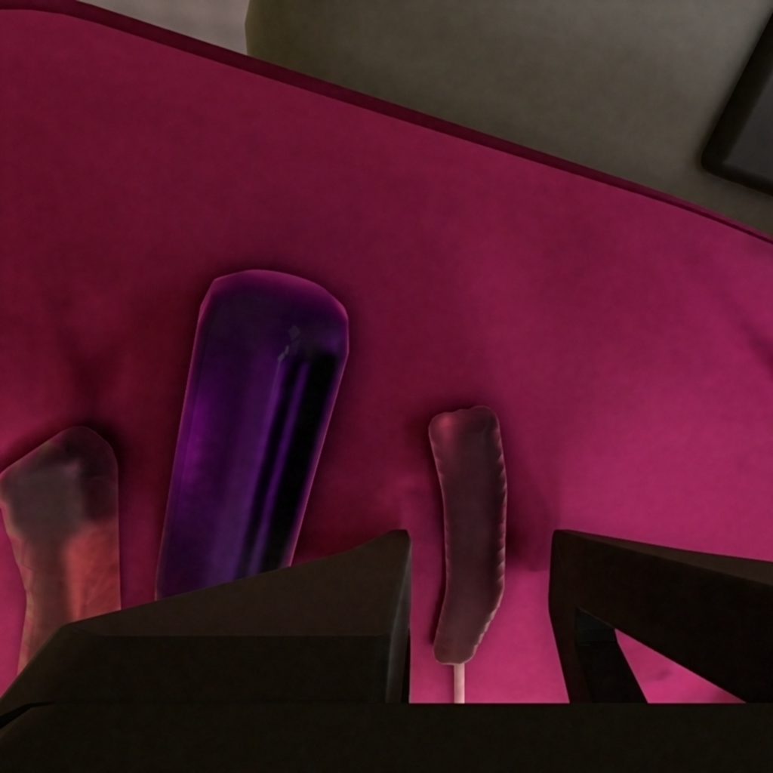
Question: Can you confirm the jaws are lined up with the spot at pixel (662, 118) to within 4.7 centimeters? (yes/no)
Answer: No.

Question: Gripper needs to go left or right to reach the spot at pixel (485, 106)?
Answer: The spot at pixel (485, 106) is positioned to the gripper's right.

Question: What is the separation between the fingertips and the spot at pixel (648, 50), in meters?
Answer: The spot at pixel (648, 50) is located 0.150 meters from the end effector's fingertips.

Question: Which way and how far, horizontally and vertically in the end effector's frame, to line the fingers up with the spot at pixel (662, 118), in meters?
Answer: In the gripper frame, pointing the fingers straight at the spot at pixel (662, 118) calls for a shift of 0.062 meters to the right and 0.082 meters up.

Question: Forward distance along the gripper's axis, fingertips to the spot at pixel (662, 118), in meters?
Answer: Measured along the approach axis, the fingertips are short of the spot at pixel (662, 118) by 0.102 meters.

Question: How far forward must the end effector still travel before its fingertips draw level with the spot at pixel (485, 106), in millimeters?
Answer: The remaining forward travel before the fingers are even with the spot at pixel (485, 106) is 102 millimeters.

